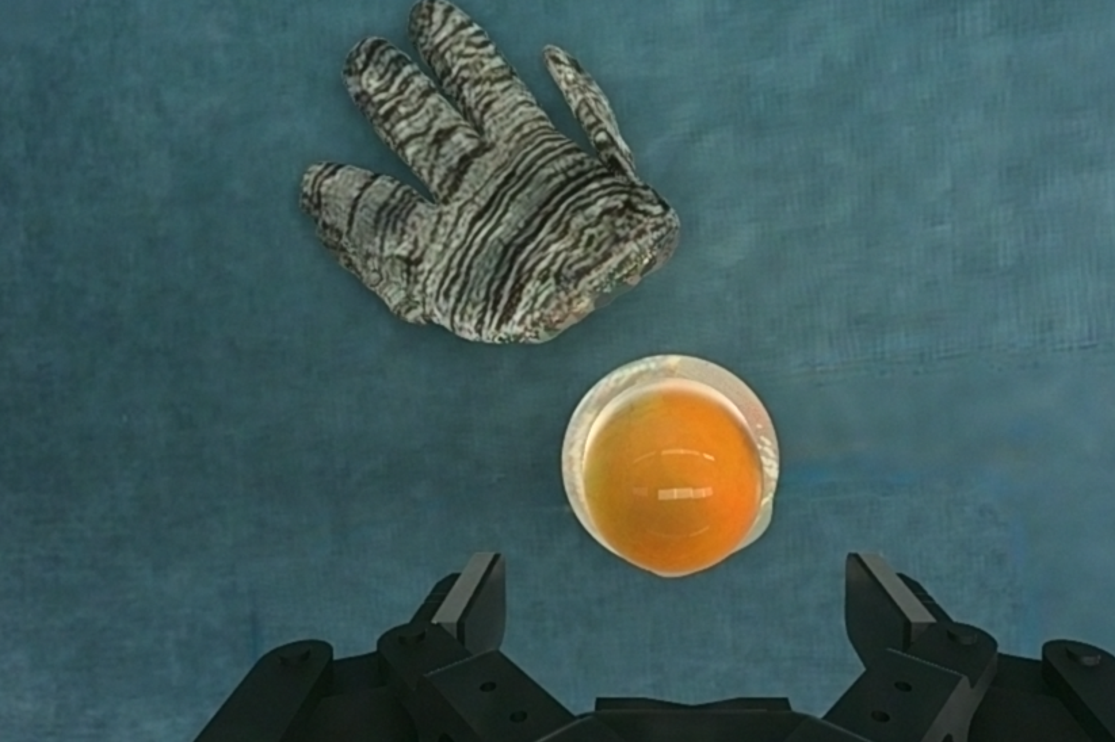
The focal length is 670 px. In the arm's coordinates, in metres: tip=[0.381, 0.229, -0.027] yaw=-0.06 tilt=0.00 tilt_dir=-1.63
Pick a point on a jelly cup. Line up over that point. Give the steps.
Jelly cup: at (665, 451)
Going straight down, the gripper lands at: (668, 513)
Gap right in the picture ≈ -0.001 m
Gap up in the picture ≈ 0.019 m
Picture right, in the arm's axes = (cos(yaw), sin(yaw)) = (cos(-0.06), sin(-0.06)) = (0.998, -0.060)
Picture up, in the arm's axes = (-sin(yaw), cos(yaw)) = (0.060, 0.998)
Move = gap right · picture right + gap up · picture up = -0.001 · (0.998, -0.060) + 0.019 · (0.060, 0.998) = (0.000, 0.019) m
Goal = tip + move = (0.381, 0.229) + (0.000, 0.019) = (0.381, 0.248) m
Length of the move = √(0.000² + 0.019²) = 0.019 m
Lined up to begin with (within 0.02 m)? 0.019 < 0.02, so yes
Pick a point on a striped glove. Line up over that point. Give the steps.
Striped glove: at (520, 217)
Going straight down, the gripper lands at: (668, 513)
Gap right in the picture ≈ -0.054 m
Gap up in the picture ≈ 0.101 m
Picture right, in the arm's axes = (cos(yaw), sin(yaw)) = (cos(-0.06), sin(-0.06)) = (0.998, -0.060)
Picture up, in the arm's axes = (-sin(yaw), cos(yaw)) = (0.060, 0.998)
Move = gap right · picture right + gap up · picture up = -0.054 · (0.998, -0.060) + 0.101 · (0.060, 0.998) = (-0.048, 0.104) m
Goal = tip + move = (0.381, 0.229) + (-0.048, 0.104) = (0.333, 0.333) m
Length of the move = √((-0.048)² + 0.104²) = 0.115 m
Lined up to begin with (within 0.02 m)? 0.115 ≥ 0.02, so no
